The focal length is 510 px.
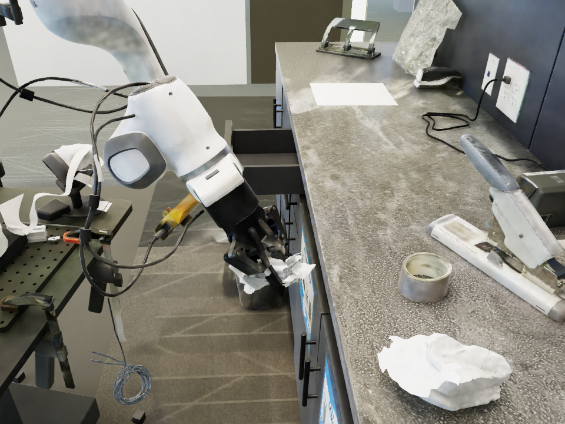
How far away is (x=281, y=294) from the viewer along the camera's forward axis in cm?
205.3

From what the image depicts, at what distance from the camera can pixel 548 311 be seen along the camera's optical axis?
2.754ft

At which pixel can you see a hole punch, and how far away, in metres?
(329, 48), 2.187 metres

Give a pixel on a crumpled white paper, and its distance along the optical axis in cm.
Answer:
(435, 362), 64.8 cm

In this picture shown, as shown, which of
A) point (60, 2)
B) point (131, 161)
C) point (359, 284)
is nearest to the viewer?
point (60, 2)

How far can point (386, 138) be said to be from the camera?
4.724 ft

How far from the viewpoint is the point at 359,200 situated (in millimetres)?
1148

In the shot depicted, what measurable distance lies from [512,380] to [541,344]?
100mm

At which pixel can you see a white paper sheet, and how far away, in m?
[363,93], 1.742 m

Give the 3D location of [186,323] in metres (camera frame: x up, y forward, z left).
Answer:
(-0.442, 1.999, 0.382)

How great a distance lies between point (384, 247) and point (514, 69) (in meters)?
0.789

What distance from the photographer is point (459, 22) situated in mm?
1799

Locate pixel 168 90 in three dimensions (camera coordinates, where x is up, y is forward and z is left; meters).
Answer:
(0.163, 0.678, 0.154)

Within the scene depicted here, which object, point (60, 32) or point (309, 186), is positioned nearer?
point (60, 32)

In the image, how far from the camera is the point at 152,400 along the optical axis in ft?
5.558

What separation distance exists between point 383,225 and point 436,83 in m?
0.925

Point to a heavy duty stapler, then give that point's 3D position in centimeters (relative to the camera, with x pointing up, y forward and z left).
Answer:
[519,238], at (-4.6, 87.5, -40.9)

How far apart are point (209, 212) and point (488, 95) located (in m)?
1.196

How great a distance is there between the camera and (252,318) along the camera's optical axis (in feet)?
6.672

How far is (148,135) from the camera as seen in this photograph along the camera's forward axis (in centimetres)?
70.3

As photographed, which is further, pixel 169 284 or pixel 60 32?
pixel 169 284
